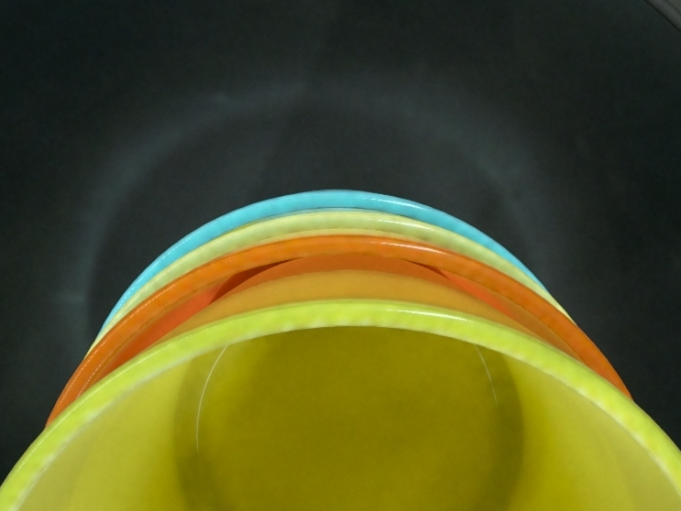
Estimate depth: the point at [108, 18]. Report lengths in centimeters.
25.2 centimeters

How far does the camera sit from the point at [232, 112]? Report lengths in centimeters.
27.7 centimeters

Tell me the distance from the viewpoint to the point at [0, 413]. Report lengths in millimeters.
276 millimeters

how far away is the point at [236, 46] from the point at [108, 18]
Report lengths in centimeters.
2.7 centimeters

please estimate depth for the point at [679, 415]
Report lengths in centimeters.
26.9 centimeters

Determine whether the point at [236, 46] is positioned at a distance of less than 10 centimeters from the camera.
no

